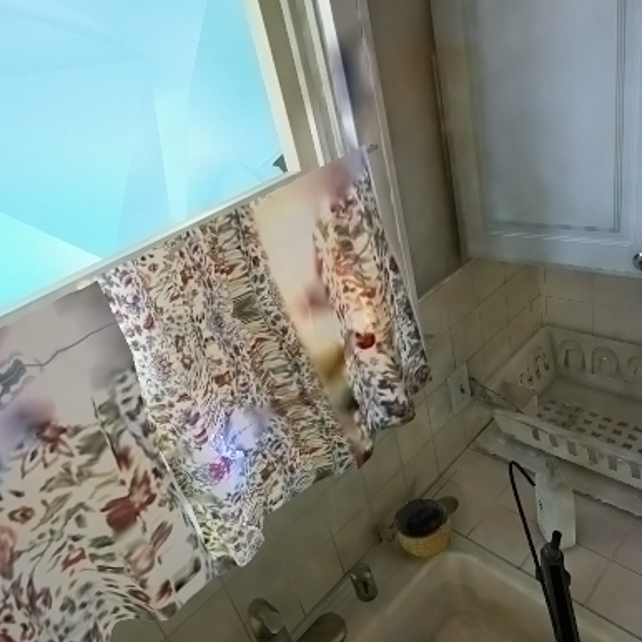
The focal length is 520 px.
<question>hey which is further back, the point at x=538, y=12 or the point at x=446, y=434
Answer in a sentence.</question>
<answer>Comparing the point at x=538, y=12 with the point at x=446, y=434, the object at greater depth is the point at x=446, y=434.</answer>
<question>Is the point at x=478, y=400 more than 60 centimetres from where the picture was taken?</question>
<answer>Yep</answer>
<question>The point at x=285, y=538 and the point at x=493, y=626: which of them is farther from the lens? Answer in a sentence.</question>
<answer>As for the point at x=285, y=538 and the point at x=493, y=626, the farther away is the point at x=493, y=626.</answer>
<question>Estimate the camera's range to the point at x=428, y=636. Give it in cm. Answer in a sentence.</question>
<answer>The point at x=428, y=636 has a depth from the camera of 110.0 centimetres.</answer>
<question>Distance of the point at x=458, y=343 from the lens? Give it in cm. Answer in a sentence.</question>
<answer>The distance from the camera to the point at x=458, y=343 is 118.2 centimetres.</answer>
